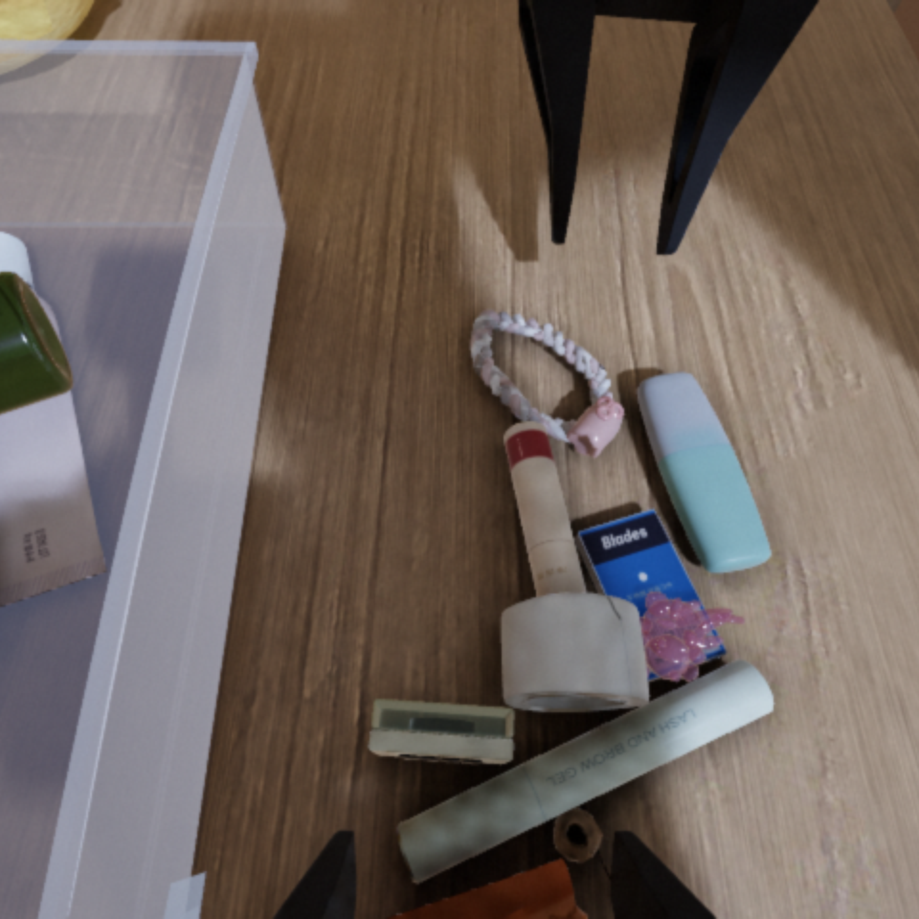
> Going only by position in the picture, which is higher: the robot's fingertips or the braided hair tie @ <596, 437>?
the braided hair tie @ <596, 437>
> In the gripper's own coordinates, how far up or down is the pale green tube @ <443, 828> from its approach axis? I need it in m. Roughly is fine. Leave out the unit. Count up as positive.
-0.04
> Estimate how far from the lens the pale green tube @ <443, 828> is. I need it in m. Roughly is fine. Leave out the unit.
0.17
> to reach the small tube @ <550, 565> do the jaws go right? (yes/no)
yes
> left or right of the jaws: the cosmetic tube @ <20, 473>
left
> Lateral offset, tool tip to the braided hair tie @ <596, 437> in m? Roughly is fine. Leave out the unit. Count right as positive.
0.05
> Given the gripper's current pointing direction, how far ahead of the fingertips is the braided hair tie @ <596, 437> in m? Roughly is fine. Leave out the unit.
0.12
